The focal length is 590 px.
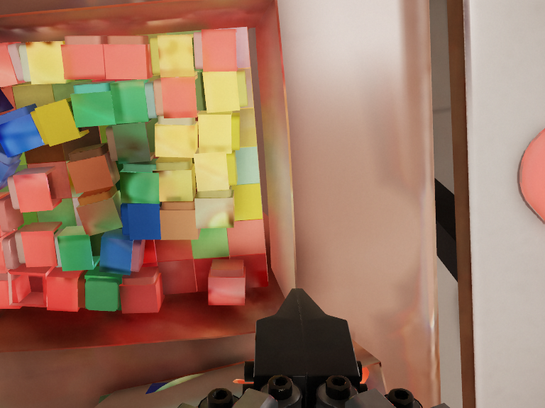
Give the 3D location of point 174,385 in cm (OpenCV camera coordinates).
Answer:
(-4.6, 8.6, 27.8)

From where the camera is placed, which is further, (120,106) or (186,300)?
(186,300)

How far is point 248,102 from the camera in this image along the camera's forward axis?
23.2 centimetres

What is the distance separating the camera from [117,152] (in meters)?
0.22

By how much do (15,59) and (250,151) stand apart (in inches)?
3.68

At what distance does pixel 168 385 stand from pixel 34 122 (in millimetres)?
136

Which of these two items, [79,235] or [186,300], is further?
[186,300]

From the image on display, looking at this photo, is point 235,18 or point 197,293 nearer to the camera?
point 235,18

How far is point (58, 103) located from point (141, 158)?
0.04 meters

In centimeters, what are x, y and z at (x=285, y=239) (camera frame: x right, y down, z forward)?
(0.5, 1.4, 23.9)

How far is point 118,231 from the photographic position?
9.55 inches

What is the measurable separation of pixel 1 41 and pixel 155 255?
0.339 ft

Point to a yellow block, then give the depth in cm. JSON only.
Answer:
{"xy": [228, 98], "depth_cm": 22.0}

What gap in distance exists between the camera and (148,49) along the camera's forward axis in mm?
220

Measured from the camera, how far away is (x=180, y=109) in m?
0.22

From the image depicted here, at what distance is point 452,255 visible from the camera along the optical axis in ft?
1.58

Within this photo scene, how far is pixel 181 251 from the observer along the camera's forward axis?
24.9 centimetres

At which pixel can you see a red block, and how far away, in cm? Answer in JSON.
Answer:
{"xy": [169, 104], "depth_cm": 22.0}

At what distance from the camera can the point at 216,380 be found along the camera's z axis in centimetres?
27.3
